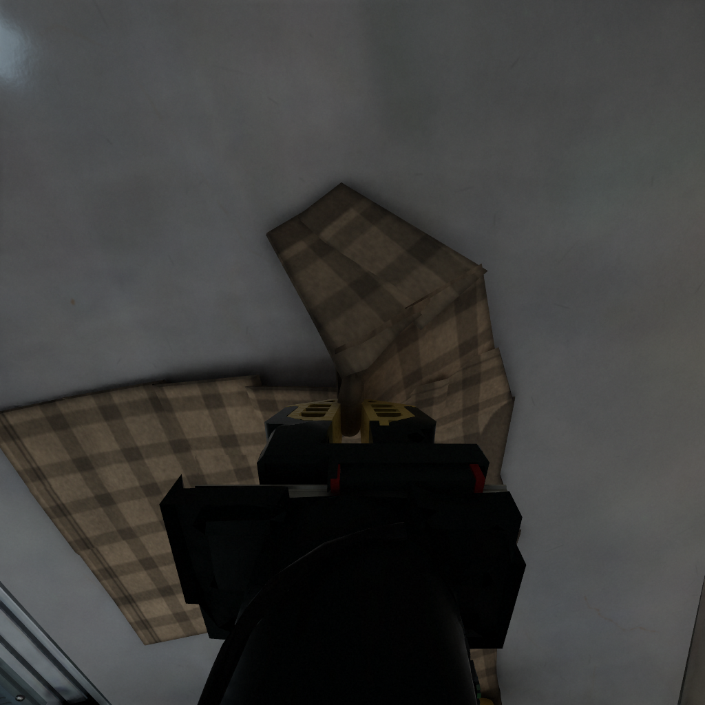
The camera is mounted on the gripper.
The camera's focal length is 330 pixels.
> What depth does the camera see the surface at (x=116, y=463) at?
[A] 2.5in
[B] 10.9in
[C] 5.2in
[B] 10.9in
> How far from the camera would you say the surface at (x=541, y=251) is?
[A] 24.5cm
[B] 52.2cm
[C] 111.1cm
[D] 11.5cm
[A] 24.5cm
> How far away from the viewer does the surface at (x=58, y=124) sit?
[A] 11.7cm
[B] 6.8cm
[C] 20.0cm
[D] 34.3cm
[C] 20.0cm
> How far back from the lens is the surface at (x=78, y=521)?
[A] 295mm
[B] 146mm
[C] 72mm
[A] 295mm
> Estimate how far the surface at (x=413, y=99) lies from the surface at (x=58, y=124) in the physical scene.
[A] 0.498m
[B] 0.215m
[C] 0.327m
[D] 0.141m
[B] 0.215m
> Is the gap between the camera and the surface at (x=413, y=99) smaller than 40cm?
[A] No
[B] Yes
[B] Yes
